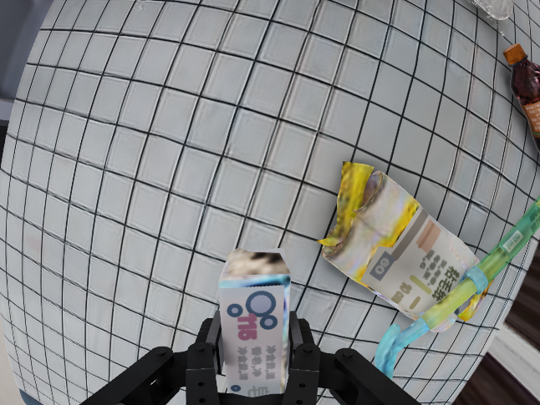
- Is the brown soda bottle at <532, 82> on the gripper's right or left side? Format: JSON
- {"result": "right"}
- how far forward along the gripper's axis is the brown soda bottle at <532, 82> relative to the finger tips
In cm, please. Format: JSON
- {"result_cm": 5.0}
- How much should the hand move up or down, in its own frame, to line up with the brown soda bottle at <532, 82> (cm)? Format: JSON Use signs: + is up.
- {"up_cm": 20.7}
